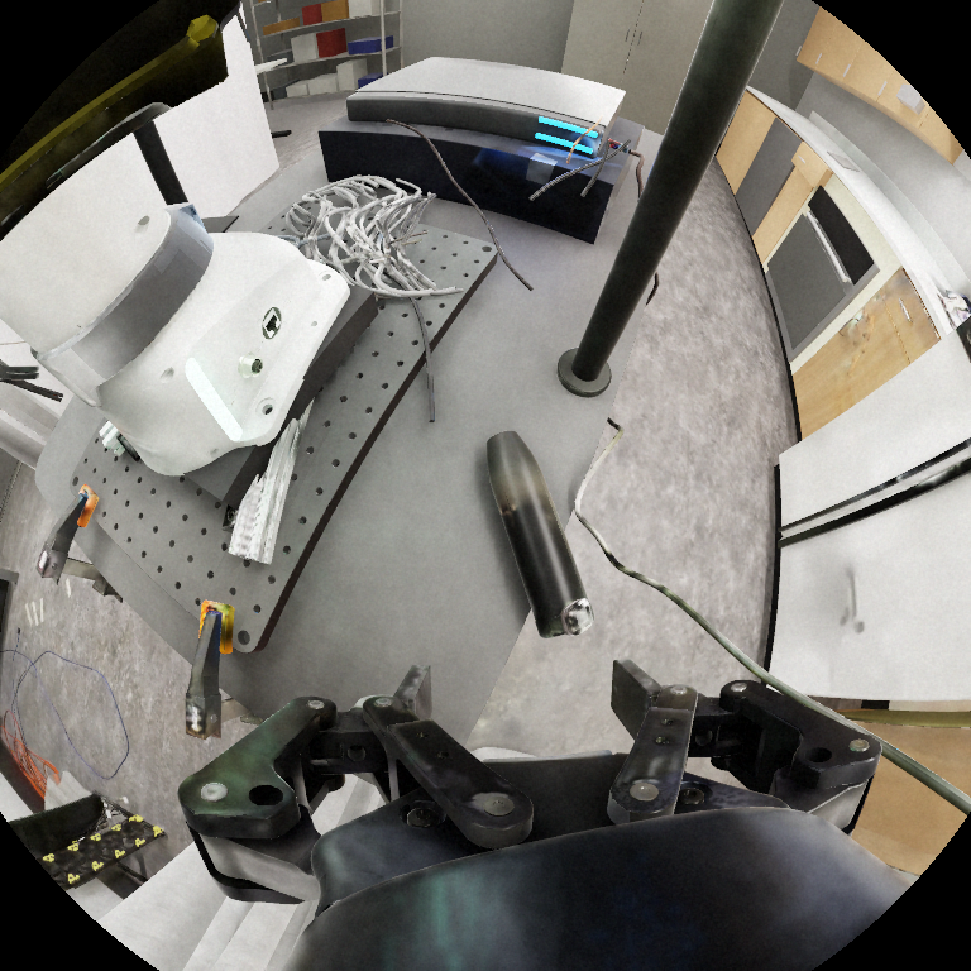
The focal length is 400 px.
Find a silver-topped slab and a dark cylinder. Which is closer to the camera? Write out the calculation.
Silver-topped slab: pixel (421, 96), depth ~ 32.8 cm
Dark cylinder: pixel (569, 599), depth ~ 24.9 cm
Comparison: 24.9 < 32.8
Answer: dark cylinder
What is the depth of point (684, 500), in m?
1.254
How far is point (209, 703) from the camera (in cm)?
20.5
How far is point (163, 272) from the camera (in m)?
0.137
